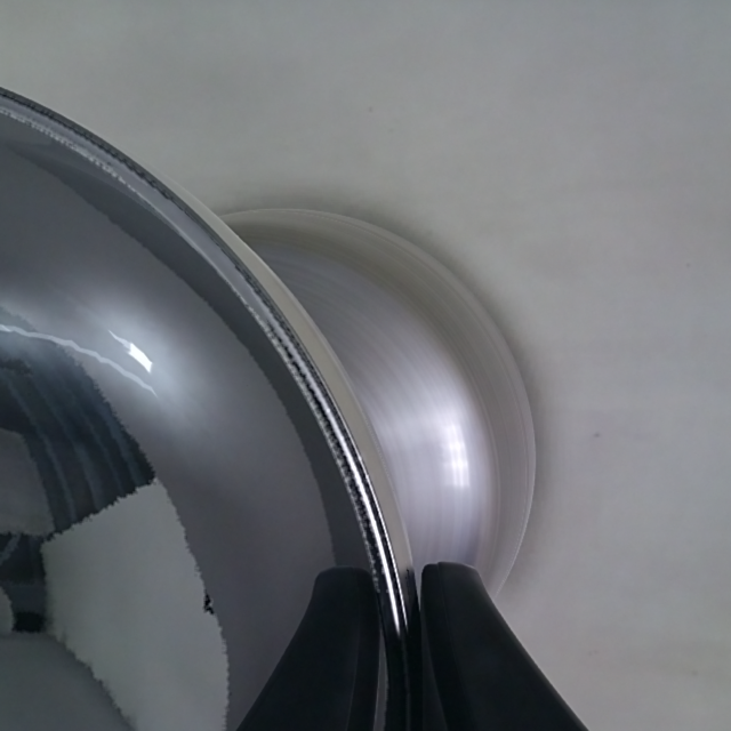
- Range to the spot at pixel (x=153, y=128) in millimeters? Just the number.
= 233
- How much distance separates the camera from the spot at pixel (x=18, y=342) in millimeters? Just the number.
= 140
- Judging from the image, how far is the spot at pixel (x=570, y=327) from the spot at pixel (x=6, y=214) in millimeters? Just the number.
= 144
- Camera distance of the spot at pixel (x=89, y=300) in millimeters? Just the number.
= 132
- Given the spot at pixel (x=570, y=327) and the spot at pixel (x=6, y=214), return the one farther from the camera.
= spot at pixel (x=570, y=327)
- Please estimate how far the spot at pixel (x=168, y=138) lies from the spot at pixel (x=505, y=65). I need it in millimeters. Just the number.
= 97
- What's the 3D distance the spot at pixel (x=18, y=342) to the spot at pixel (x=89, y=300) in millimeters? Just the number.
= 18
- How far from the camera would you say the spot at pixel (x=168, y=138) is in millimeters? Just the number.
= 232
